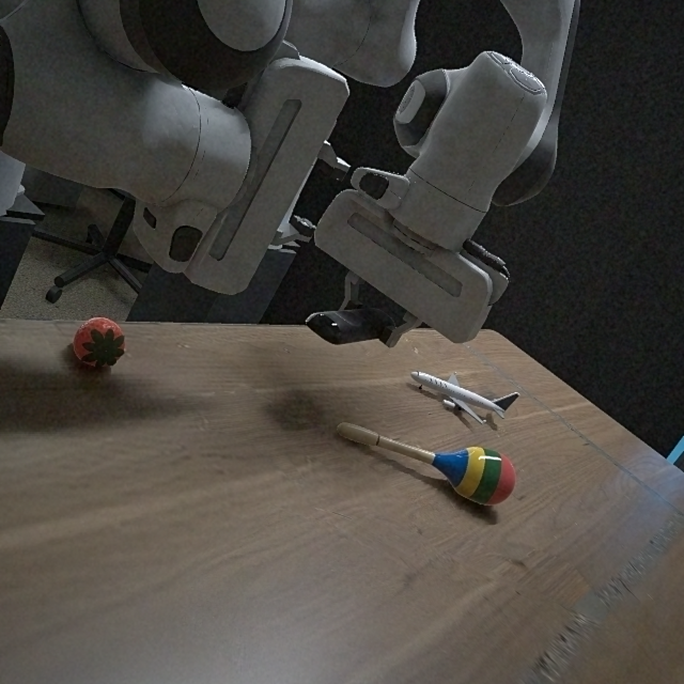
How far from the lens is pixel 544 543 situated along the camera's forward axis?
0.839 metres

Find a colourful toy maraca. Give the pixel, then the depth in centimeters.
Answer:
[492, 485], 80.7 centimeters

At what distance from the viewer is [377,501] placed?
735 mm

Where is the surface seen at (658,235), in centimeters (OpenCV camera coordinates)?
(95.8, -32.2, 243.3)

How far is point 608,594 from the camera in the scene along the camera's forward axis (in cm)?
81.2

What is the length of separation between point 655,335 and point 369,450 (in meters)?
1.888

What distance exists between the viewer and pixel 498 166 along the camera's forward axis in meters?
0.751

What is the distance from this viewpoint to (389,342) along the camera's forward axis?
830 mm

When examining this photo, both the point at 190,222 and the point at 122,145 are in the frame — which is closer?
the point at 122,145

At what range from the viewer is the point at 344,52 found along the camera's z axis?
3.719ft

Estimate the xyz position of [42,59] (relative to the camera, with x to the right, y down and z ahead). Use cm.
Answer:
(-17.9, -16.9, 48.0)

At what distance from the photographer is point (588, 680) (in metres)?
0.658

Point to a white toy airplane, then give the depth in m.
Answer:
(467, 397), 1.053 m

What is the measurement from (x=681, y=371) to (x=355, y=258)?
6.197 ft

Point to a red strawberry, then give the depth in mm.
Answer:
(103, 350), 669 mm

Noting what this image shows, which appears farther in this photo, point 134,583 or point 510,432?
point 510,432

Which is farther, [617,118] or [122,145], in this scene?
[617,118]

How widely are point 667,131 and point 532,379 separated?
1439 millimetres

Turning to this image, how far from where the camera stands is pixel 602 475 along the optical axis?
44.28 inches

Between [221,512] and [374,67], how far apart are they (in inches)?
31.19
